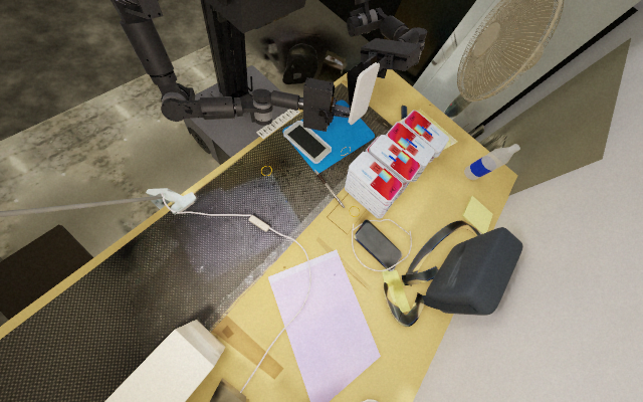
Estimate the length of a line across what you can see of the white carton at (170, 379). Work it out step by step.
Actual size ≈ 9.9 cm
Edges: (147, 357), (188, 397)
Size in pixels = √((188 - 147)² + (397 - 357)²) = 57 px
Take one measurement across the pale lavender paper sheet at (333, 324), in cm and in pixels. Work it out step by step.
Actual size ≈ 21.5 cm
Edges: (290, 342), (362, 313)
Size in pixels = √((362 - 290)² + (342 - 313)²) = 78 px
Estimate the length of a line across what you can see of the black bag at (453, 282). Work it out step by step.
Actual size ≈ 40.0 cm
Edges: (408, 326), (508, 230)
Size in pixels = √((508 - 408)² + (326 - 230)²) = 139 px
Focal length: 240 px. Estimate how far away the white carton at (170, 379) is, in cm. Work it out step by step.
Depth = focal length · actual size / size in pixels = 240 · 9.9 / 57 = 41.7 cm
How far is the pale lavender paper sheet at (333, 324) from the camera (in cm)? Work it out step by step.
Depth = focal length · actual size / size in pixels = 240 · 21.5 / 78 = 66.2 cm
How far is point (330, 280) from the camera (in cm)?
69.8
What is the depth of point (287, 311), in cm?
64.4
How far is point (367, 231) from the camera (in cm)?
77.2
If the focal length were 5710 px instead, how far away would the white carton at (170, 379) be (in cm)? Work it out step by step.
Depth = focal length · actual size / size in pixels = 5710 · 9.9 / 57 = 991.7 cm
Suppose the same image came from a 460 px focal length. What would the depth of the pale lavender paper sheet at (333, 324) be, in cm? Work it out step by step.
Depth = focal length · actual size / size in pixels = 460 · 21.5 / 78 = 126.8 cm
